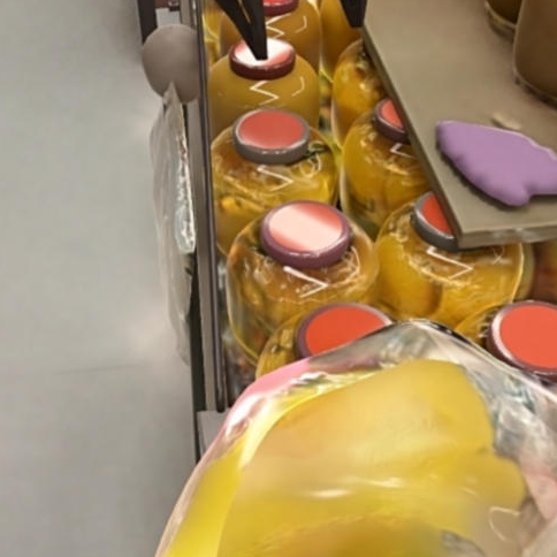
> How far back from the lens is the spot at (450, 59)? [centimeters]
Maybe 81 centimeters.
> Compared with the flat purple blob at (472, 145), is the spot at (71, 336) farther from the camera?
Yes
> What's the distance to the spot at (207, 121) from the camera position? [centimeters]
65 centimeters from the camera.
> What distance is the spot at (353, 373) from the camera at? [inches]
It's 12 inches away.
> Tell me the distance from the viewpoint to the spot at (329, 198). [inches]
Maybe 30 inches.
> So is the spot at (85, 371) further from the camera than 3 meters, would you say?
No
